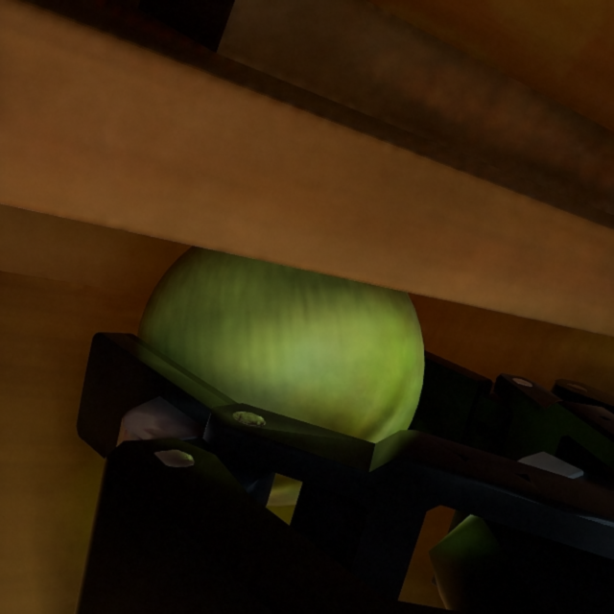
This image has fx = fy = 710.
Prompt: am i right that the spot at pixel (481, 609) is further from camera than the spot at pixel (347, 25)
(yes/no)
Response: No

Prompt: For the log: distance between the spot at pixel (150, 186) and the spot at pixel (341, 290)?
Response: Roughly 7 centimetres

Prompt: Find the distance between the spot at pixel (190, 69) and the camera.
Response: Roughly 7 centimetres

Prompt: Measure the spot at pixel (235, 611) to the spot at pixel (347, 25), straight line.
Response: Roughly 9 centimetres

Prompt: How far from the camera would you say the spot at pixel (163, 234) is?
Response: Roughly 8 centimetres

